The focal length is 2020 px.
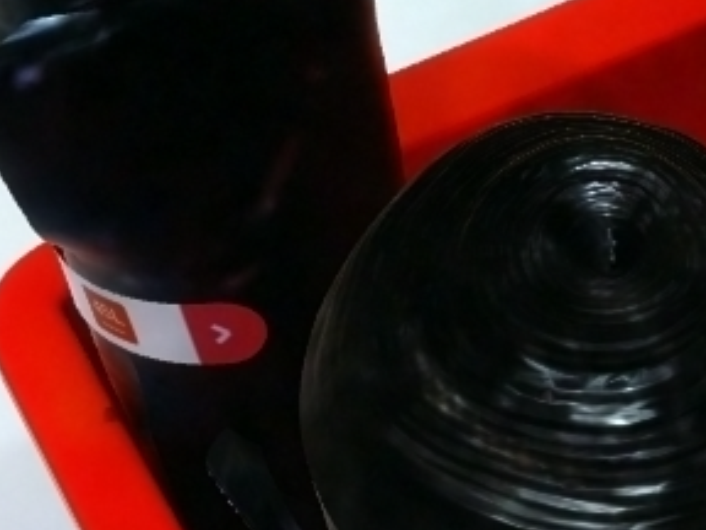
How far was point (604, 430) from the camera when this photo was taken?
0.123 m

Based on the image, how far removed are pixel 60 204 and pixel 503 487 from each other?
0.105 m

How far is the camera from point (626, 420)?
0.123 m

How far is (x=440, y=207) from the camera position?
0.451ft

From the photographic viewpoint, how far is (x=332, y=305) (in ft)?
0.449

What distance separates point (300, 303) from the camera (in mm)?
232

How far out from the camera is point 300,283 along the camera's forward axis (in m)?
0.230

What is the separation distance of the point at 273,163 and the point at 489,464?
0.321 ft

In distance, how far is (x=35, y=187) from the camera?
21.4 cm

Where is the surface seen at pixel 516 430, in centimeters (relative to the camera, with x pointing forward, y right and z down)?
(12.4, 1.0, 1.0)

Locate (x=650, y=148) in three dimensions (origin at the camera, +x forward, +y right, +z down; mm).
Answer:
(138, 20, -8)

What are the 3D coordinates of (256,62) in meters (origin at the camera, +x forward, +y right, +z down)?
(0.206, -0.010, -0.021)

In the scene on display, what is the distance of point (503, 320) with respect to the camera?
0.128 metres

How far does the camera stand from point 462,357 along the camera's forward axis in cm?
12.8
